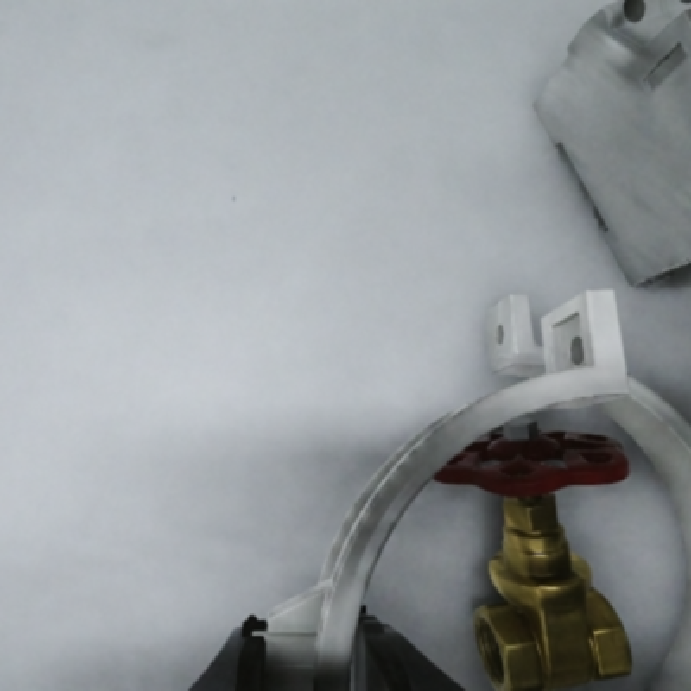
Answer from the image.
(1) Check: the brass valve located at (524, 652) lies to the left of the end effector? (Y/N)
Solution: N
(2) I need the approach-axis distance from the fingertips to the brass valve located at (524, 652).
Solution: 33 millimeters
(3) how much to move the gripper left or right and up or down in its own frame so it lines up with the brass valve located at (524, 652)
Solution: right: 60 millimeters, down: 20 millimeters
